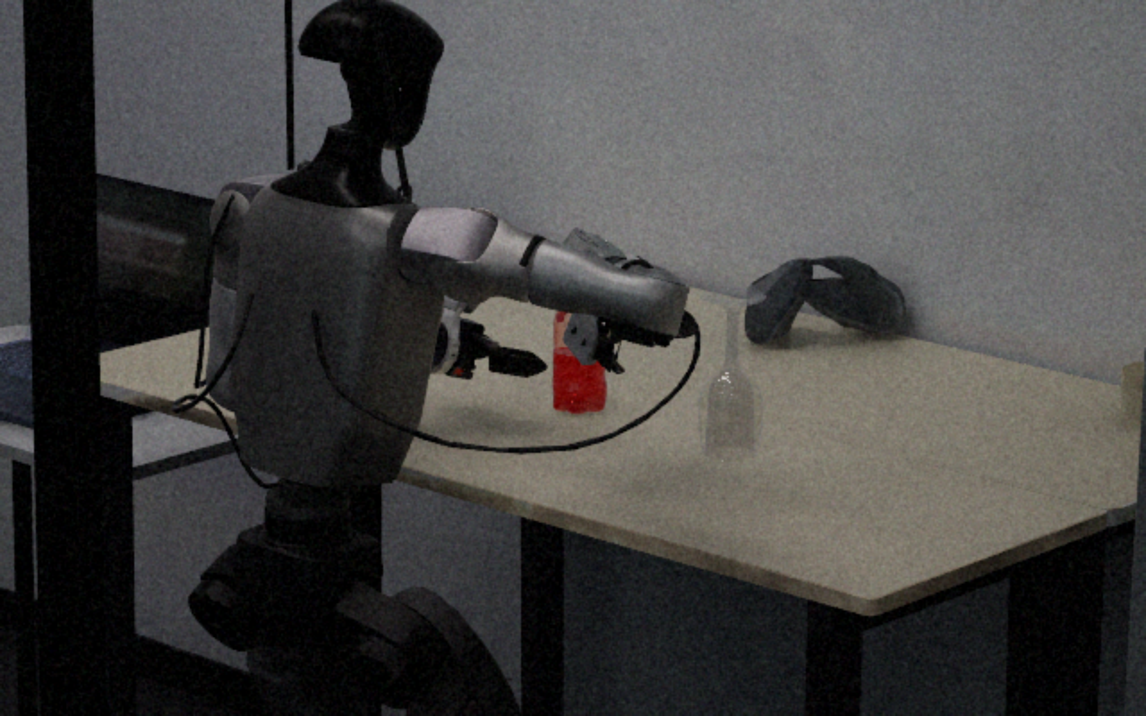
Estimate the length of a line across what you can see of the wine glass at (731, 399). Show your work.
Real size ≈ 18.4 cm
Edge pixels: (730, 461), (733, 288)
Apparent size = √((733 - 730)² + (461 - 288)²) = 173 px
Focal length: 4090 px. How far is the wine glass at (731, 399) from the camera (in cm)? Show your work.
Depth = focal length × real size / apparent size = 4090 × 18.4 / 173 = 435.0 cm
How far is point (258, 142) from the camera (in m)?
5.60
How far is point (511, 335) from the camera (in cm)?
484.1
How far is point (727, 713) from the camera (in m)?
5.20
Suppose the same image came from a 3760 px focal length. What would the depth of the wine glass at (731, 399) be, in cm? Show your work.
Depth = focal length × real size / apparent size = 3760 × 18.4 / 173 = 399.9 cm
